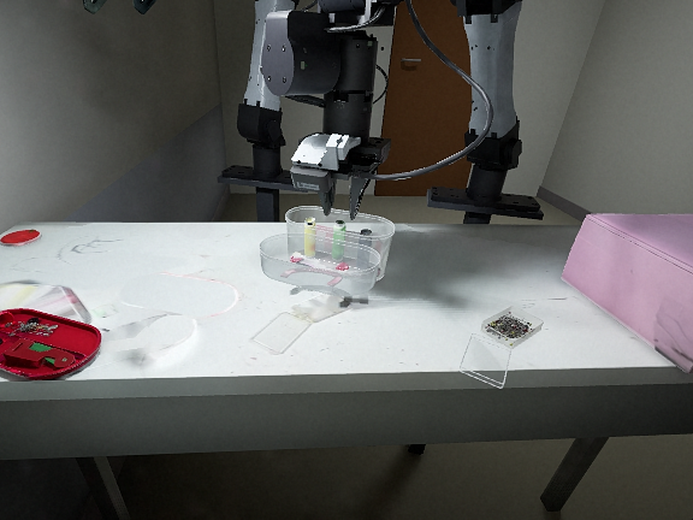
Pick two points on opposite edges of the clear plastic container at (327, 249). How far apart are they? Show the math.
Actual span: about 15.6 cm
Edge pixels: (267, 238), (385, 261)
Span in the image = sqrt((385 - 267)^2 + (261 - 238)^2) = 120 px
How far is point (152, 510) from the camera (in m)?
0.95
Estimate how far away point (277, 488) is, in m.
1.01
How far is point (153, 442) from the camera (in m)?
0.40
